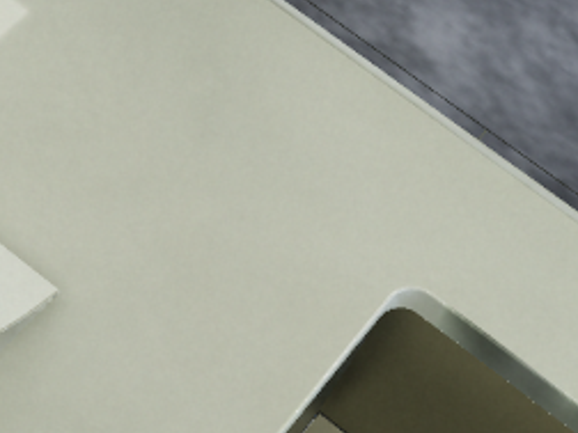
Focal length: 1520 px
Q: what's the gap in depth from the surface at (395, 402) to the surface at (510, 14)
A: 3.8 ft
Q: Guess how far the surface at (386, 30) is from the lens.
A: 6.1 ft
Q: Estimate how far from the lens the surface at (519, 33) is.
A: 6.3 ft
Q: Not the pixel distance, the real one: how far is the surface at (485, 81) from the surface at (510, 14)?
A: 0.4 ft
